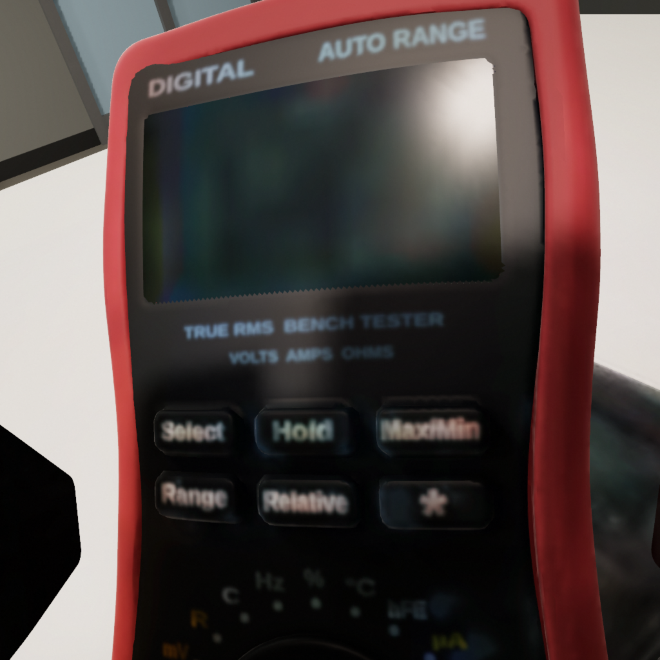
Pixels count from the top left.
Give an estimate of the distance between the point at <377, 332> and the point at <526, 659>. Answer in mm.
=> about 47 millimeters
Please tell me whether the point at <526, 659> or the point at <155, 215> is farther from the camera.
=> the point at <155, 215>
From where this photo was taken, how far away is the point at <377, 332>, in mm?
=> about 83 millimeters
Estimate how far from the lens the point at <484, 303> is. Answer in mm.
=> about 80 millimeters
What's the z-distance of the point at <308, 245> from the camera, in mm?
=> about 88 millimeters
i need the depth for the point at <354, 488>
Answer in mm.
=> about 80 millimeters
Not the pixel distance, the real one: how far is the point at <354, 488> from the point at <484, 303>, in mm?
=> about 31 millimeters
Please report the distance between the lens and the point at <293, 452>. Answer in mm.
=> about 83 millimeters
